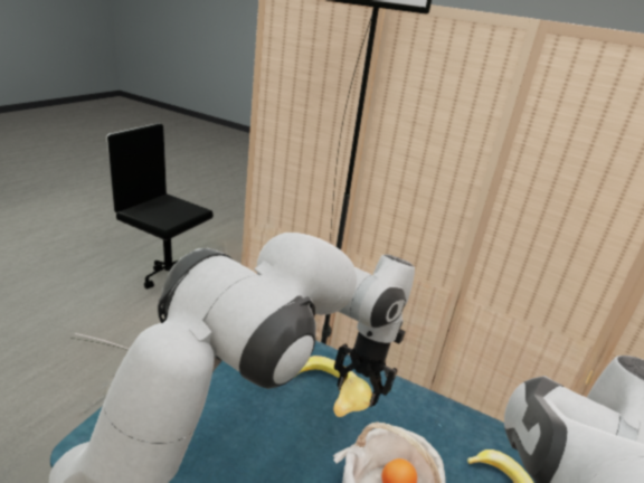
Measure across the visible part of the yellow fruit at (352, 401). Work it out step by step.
Actual size ≈ 8.0 cm
Endpoints: (348, 413), (362, 379)
Size in pixels = √((362 - 348)² + (413 - 379)²) = 37 px
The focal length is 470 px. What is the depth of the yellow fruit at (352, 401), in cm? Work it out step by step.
Depth = focal length × actual size / size in pixels = 470 × 8.0 / 37 = 101.6 cm
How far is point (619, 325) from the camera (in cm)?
150.0
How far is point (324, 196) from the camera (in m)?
1.922
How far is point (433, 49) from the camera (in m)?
1.573
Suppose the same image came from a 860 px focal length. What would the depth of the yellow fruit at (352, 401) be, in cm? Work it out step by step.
Depth = focal length × actual size / size in pixels = 860 × 8.0 / 37 = 185.9 cm
